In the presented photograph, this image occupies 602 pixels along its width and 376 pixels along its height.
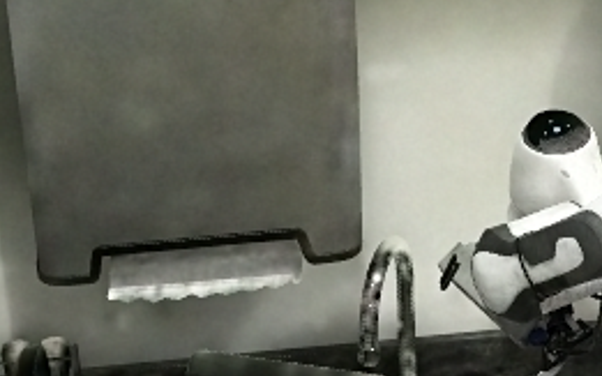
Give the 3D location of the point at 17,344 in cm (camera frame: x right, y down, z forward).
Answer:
(-31.2, 17.3, 236.6)

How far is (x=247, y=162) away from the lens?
2.134 meters

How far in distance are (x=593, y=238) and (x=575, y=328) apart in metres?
0.385

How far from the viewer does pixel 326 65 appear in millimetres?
2096

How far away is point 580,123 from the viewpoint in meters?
2.118

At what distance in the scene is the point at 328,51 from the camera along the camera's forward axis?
2.089 meters

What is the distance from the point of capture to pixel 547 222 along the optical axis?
2072 mm

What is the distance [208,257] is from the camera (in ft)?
7.298

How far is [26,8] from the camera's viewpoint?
2038 millimetres

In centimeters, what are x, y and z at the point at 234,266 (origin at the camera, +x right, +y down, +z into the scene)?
(-7.0, 8.2, 223.1)

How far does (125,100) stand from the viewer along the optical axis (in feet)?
6.859

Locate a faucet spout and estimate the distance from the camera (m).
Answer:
(404, 312), 2.356 m
